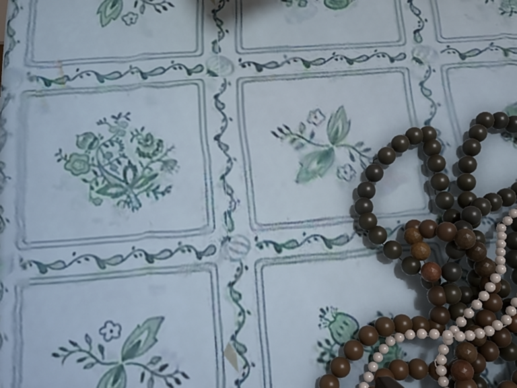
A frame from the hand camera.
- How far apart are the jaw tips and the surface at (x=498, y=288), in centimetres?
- 14.3cm
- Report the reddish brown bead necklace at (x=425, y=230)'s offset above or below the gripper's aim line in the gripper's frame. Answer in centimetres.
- down: 1.4cm
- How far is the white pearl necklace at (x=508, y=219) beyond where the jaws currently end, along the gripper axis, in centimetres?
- 11.5cm
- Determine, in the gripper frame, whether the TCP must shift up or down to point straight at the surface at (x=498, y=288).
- down
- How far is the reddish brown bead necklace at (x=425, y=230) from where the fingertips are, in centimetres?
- 13.3cm
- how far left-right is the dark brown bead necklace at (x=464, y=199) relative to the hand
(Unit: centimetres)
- right: 9.7cm
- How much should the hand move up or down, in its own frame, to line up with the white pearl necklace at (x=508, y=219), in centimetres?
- down: 1.4cm
